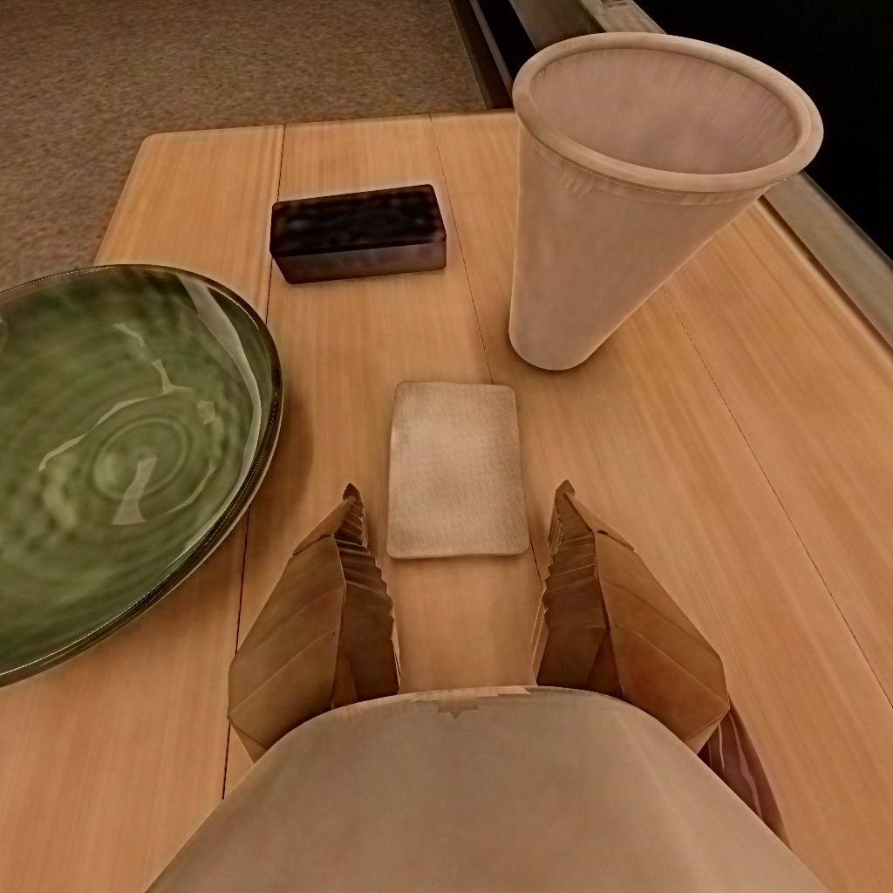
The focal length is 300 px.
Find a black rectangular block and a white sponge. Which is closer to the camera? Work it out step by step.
Black rectangular block: pixel (375, 237), depth ≈ 22.0 cm
White sponge: pixel (445, 445), depth ≈ 16.3 cm
Comparison: 16.3 < 22.0
Answer: white sponge
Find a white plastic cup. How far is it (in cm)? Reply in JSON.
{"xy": [619, 209], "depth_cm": 10.1}
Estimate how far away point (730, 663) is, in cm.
14.8
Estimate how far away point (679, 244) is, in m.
0.11
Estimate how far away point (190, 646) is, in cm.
14.9
